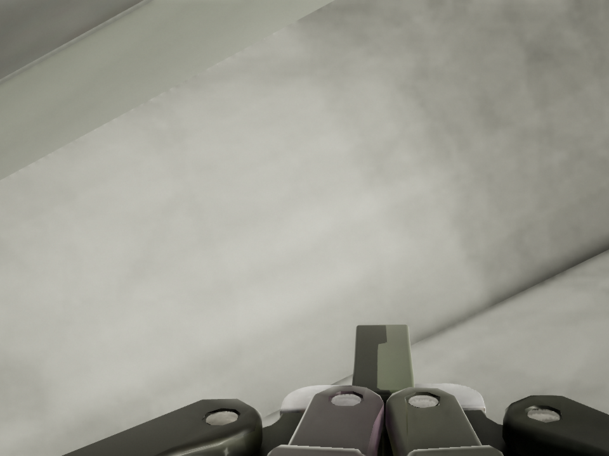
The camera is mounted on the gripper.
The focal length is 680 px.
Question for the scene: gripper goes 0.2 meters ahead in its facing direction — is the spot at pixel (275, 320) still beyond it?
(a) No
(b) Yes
(a) No
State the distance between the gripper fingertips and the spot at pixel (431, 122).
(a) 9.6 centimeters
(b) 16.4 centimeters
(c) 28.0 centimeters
(a) 9.6 centimeters
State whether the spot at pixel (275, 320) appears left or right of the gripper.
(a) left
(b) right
(a) left
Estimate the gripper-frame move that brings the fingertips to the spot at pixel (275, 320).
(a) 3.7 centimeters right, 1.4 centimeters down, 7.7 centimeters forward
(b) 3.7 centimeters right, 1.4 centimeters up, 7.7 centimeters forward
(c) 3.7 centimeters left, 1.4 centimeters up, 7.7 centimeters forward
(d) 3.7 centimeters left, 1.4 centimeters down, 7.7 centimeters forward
(d) 3.7 centimeters left, 1.4 centimeters down, 7.7 centimeters forward
